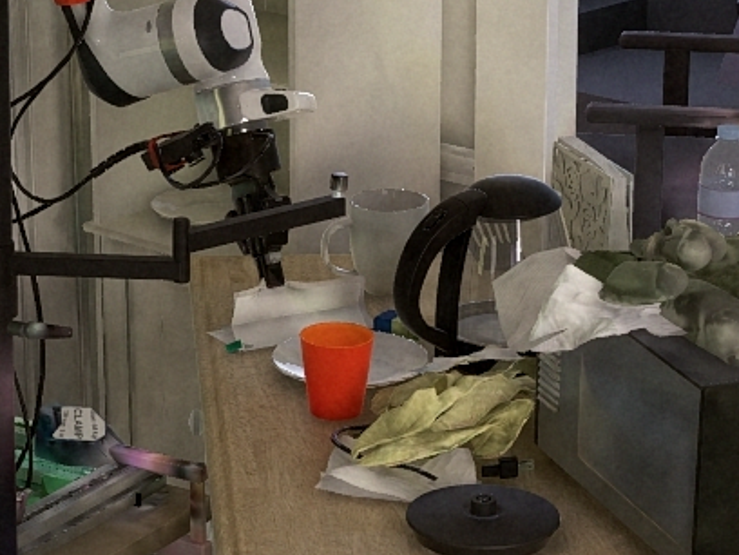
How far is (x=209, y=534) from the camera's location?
328.2cm

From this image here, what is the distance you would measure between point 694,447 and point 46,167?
1636 millimetres

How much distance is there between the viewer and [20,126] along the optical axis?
3.848 metres

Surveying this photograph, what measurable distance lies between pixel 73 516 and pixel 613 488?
0.543m

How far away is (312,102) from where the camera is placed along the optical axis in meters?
3.094

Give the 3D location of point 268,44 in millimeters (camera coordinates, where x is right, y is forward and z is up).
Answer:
(-134, 3667, 310)

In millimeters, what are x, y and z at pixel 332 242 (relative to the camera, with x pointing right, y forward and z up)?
(-48, 3572, 46)

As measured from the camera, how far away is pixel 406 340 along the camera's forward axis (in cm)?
306.8

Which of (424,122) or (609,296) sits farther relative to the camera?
(424,122)

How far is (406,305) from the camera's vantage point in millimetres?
2960

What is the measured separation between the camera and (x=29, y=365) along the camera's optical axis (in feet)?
12.991

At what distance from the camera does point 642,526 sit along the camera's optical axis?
2.579m

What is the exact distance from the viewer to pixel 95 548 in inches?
108.01

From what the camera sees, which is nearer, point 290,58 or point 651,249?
point 651,249

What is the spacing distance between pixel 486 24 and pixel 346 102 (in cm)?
22.9

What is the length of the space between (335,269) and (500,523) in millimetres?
725

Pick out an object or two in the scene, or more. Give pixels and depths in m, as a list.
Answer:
- napkin holder (618,223): 3.187 m
- orange cup (337,376): 2.860 m
- toaster oven (685,418): 2.469 m
- green dish cloth (477,403): 2.758 m

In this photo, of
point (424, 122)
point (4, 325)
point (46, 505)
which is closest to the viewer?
point (4, 325)
